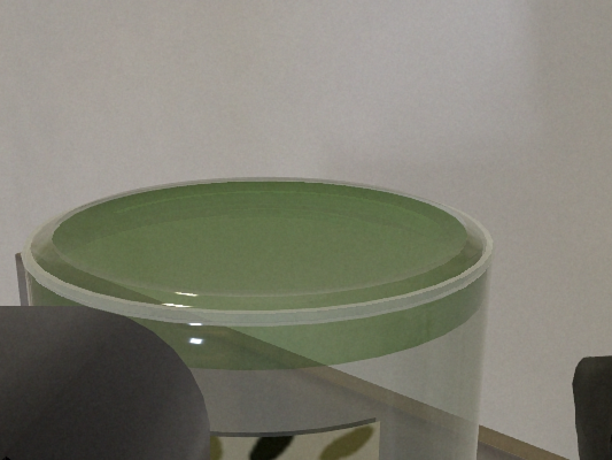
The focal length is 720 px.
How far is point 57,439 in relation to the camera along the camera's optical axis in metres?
0.02

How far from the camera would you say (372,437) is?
3.47 inches

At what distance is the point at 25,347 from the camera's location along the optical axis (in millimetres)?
25

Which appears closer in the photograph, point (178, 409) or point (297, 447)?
point (178, 409)

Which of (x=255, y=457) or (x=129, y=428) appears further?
(x=255, y=457)

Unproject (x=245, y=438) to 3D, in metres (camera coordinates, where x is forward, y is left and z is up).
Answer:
(0.084, 0.007, -0.025)

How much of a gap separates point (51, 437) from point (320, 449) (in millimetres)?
69

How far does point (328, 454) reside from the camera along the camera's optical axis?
0.09m

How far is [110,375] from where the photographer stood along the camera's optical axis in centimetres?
2.6

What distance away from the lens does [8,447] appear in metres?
0.02

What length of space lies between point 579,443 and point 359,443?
0.135 ft

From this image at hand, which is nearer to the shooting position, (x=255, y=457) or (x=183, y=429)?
(x=183, y=429)

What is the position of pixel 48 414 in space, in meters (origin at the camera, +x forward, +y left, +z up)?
(0.021, 0.008, -0.005)

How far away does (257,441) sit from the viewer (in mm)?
84

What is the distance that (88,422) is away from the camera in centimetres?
2.2

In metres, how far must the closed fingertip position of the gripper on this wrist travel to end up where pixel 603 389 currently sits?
0.05

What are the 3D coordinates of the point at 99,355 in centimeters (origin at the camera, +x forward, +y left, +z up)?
(2.6, 0.8, -0.5)

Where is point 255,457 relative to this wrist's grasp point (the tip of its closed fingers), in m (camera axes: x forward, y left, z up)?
(-0.025, 0.001, -0.001)

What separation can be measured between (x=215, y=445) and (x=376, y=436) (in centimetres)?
2.0

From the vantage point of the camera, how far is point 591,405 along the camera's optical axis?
0.10m
